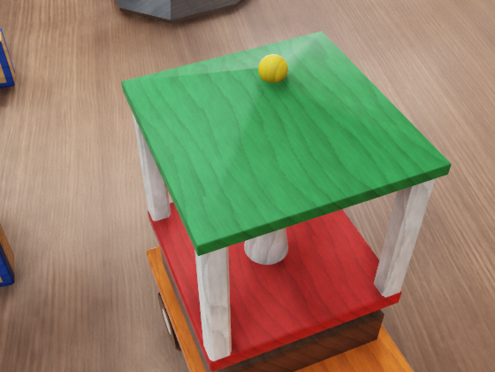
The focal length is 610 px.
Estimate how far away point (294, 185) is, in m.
0.132
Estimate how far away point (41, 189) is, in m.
0.296
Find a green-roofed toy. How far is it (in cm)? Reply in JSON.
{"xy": [223, 146], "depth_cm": 13.6}
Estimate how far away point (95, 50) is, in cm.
38.2
